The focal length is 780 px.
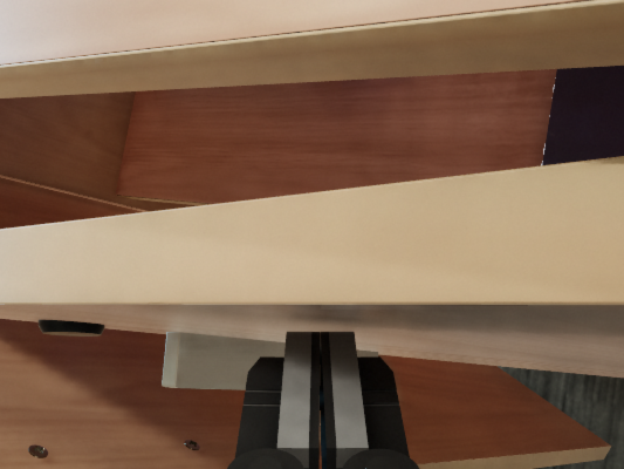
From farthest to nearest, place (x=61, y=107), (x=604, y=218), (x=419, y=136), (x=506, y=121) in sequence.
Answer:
(x=61, y=107), (x=419, y=136), (x=506, y=121), (x=604, y=218)

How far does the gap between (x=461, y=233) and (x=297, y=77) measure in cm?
3.8

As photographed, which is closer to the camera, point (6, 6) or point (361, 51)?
point (361, 51)

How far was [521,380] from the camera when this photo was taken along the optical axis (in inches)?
39.70

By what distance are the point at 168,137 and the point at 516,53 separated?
0.710 m

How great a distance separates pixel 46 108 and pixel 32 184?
0.081 meters

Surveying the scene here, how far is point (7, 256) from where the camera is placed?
18.2 cm

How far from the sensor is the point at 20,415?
386 mm

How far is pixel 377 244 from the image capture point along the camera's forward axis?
0.380 ft

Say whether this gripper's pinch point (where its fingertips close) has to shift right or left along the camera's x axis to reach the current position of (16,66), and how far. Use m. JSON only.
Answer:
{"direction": "left", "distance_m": 0.059}

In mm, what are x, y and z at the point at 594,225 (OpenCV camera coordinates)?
(34, -1, 96)

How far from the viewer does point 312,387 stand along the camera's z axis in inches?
5.41

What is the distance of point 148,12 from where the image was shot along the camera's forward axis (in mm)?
128

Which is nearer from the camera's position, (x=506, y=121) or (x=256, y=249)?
(x=256, y=249)

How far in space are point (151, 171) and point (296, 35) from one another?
70.3 centimetres

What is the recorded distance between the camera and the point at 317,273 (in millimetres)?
122

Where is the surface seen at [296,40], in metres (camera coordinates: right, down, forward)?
(-0.002, -0.026, 0.106)

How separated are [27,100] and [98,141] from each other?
0.086m

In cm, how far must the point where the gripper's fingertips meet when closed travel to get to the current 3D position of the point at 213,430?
32.8

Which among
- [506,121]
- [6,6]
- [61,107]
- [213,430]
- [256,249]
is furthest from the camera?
[61,107]

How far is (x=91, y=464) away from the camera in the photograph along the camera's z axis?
1.232 feet

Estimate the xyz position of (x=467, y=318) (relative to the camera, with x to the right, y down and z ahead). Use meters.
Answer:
(0.026, 0.014, 0.129)

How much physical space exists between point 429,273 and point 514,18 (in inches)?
1.50

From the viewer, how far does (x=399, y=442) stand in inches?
5.13

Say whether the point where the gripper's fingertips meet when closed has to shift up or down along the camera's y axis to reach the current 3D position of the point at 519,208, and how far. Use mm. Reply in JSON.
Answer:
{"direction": "up", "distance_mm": 34}

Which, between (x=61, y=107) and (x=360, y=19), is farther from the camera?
(x=61, y=107)

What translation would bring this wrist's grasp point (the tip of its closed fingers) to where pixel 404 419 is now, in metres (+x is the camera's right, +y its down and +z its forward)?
(0.074, 0.120, 0.484)
